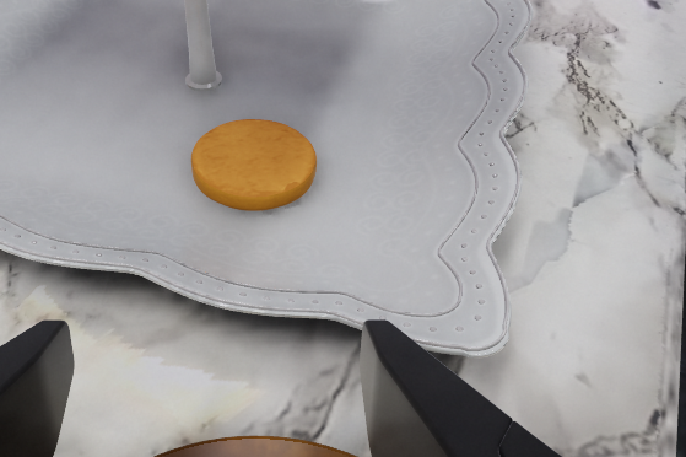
Determine the left-right offset of the orange cookie from the fingertips. Round it.
0.01 m to the right.
Tell me the along-axis distance from the gripper's tips to the orange cookie.
Options: 0.23 m | 0.11 m
0.11 m
What's the remaining forward stroke to the spot at pixel (615, 391)?
Options: 0.03 m | 0.04 m
0.04 m
The spot at pixel (615, 391): lateral and vertical shift needed to align the TCP?
Options: 0.10 m to the left, then 0.05 m up | 0.10 m to the right, then 0.05 m up | 0.10 m to the right, then 0.05 m down | 0.10 m to the left, then 0.05 m down
0.10 m to the right, then 0.05 m down
